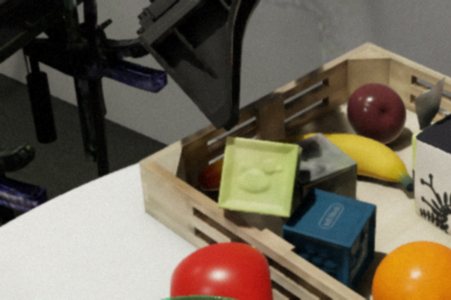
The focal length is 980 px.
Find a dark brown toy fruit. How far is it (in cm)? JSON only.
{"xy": [387, 119], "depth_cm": 86.6}
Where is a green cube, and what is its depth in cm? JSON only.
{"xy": [254, 172], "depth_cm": 71.7}
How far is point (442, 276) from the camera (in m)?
0.654
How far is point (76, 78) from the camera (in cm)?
109.1
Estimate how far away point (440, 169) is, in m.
0.762
